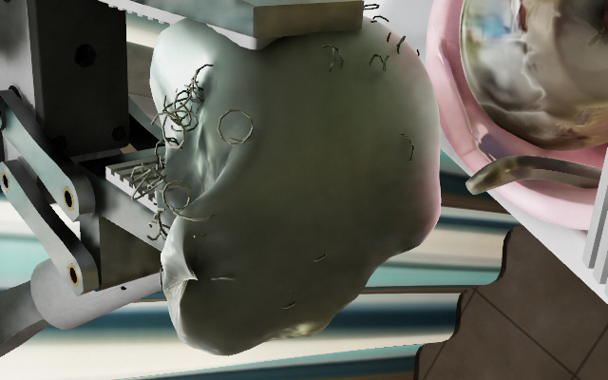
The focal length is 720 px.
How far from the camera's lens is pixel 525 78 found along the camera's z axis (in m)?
0.69

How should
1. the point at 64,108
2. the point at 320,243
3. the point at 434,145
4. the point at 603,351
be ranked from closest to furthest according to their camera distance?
1. the point at 320,243
2. the point at 434,145
3. the point at 64,108
4. the point at 603,351

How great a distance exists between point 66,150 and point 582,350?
4.910ft

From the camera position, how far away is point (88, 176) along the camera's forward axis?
16.6 cm

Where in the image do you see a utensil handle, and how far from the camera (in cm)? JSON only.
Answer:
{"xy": [532, 164], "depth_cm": 64.9}

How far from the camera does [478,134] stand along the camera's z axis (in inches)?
27.99

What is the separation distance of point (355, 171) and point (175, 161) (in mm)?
32

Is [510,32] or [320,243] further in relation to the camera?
[510,32]

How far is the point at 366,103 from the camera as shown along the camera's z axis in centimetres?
11.1

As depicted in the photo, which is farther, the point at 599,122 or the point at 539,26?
the point at 599,122

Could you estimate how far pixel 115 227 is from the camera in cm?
17.1

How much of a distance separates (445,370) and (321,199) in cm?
174.1

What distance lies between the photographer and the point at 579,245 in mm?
643

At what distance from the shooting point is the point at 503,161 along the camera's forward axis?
2.120 ft

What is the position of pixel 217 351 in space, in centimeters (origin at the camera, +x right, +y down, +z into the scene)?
(-1.3, 2.4, 10.5)

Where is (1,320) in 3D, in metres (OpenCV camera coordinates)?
(-0.245, 0.106, 0.581)

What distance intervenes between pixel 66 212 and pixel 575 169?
58.0 centimetres

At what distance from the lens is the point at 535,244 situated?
1599mm
